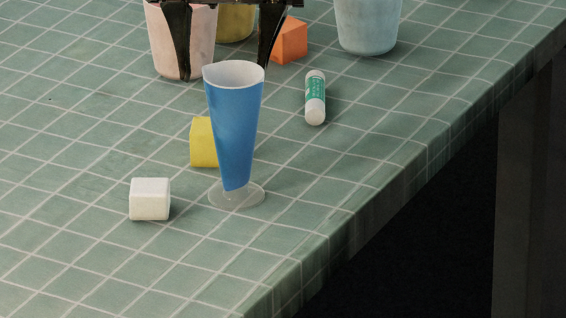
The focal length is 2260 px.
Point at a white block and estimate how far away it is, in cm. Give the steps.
Location: (150, 206)
Edges: (149, 177), (149, 219)
Size in the image = 219 - 177 = 42 px
True size ≈ 3.9 cm
Distance from the camera = focal length · true size / size in the image = 2260 · 3.9 / 42 = 209.9 cm
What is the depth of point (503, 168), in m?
2.51
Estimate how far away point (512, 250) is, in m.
2.55
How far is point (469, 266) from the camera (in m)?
3.32
